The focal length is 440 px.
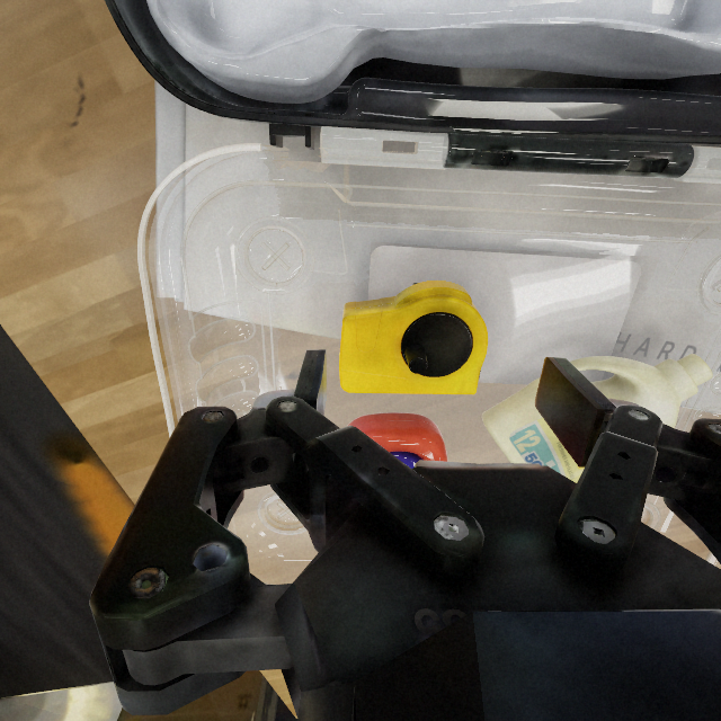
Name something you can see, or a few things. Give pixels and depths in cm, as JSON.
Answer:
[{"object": "yellow tape measure", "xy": [421, 336], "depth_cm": 18.3}]

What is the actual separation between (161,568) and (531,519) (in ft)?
0.22

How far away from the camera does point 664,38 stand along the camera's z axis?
12.5cm

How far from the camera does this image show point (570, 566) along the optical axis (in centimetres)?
7.7

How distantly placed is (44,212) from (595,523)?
36.1 centimetres

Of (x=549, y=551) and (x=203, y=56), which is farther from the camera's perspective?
(x=203, y=56)

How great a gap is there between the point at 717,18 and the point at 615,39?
27 mm

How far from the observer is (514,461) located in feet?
0.70

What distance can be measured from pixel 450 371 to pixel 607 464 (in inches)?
3.95

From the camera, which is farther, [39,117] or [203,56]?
[39,117]

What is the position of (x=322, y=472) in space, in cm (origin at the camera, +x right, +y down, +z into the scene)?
(-0.8, 2.5, 9.7)

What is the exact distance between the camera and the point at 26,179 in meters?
0.29

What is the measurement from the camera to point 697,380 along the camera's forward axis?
0.645ft

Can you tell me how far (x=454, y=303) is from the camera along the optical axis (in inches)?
6.97

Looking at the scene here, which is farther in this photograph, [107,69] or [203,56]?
[107,69]

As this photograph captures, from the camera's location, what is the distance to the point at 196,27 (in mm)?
138

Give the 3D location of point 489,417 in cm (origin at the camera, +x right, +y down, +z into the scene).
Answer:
(6.3, 2.8, 21.4)

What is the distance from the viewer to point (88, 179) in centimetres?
28.9
